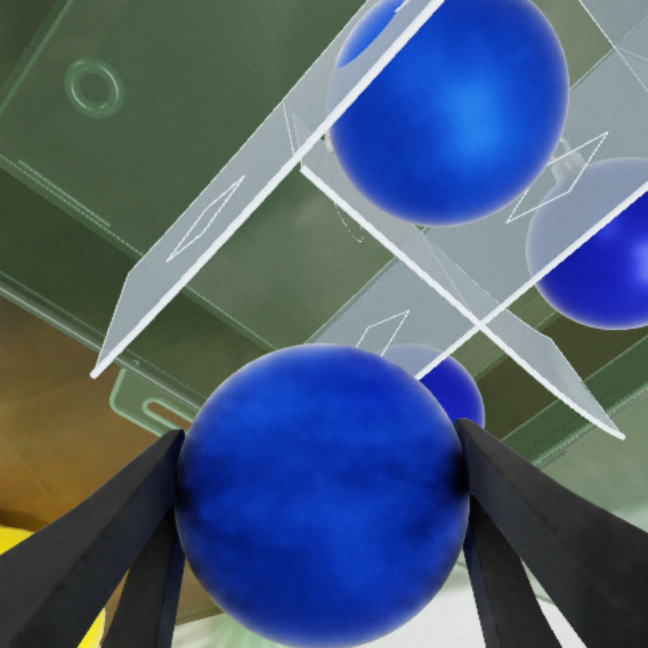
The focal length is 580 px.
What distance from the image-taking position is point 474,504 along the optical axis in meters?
0.10

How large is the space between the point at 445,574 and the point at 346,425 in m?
0.03

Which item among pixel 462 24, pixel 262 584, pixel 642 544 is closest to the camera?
pixel 642 544

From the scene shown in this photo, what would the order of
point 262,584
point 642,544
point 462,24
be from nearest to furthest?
point 642,544 < point 262,584 < point 462,24

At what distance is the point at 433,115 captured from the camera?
117mm

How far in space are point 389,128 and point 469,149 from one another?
0.02 metres

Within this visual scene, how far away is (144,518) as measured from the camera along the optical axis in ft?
0.29

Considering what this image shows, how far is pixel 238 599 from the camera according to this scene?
0.297 ft

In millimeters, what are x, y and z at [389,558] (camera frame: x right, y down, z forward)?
(10, 35, 87)

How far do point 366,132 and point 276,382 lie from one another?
0.06m

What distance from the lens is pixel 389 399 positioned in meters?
0.10

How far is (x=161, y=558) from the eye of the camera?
0.329ft

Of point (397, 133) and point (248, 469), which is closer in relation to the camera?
point (248, 469)

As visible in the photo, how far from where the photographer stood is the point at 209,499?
91 mm

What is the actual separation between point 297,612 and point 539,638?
0.04 metres

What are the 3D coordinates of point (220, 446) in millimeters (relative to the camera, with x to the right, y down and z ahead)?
(-17, 20, 93)

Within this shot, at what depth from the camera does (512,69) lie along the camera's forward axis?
115 millimetres

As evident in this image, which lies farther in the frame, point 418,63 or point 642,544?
point 418,63

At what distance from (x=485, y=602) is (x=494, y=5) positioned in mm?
113

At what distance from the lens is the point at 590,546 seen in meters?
0.07

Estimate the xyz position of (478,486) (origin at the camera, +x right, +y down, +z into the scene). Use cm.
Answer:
(2.6, 2.7, 9.8)

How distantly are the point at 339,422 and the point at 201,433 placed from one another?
2.5cm
